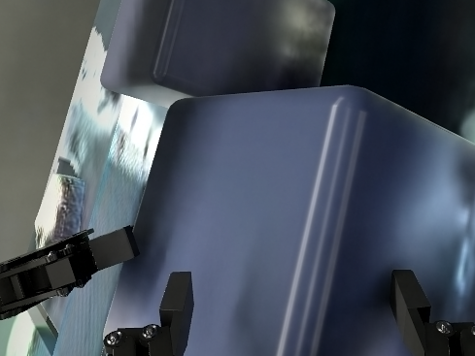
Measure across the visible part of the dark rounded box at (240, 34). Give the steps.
Real size ≈ 22.8 cm
Endpoints: (121, 1), (325, 58)
Size in the image = sqrt((325 - 121)^2 + (58 - 1)^2) = 212 px
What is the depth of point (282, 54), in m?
0.498
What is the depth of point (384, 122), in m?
0.179
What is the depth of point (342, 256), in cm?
16.7
